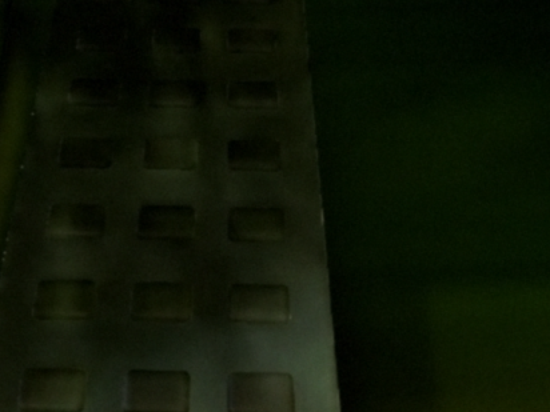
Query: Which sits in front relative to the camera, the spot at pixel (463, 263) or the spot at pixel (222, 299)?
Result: The spot at pixel (222, 299), by the look of it.
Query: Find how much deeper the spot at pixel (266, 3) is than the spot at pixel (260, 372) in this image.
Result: The spot at pixel (266, 3) sits 0.044 meters further back.
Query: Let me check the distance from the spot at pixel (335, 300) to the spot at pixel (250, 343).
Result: It comes to 0.046 meters.
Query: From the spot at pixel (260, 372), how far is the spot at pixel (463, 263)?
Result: approx 0.068 meters
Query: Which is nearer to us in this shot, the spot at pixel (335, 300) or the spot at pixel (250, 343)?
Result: The spot at pixel (250, 343).
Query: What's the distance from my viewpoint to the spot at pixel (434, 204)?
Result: Its depth is about 0.157 meters.
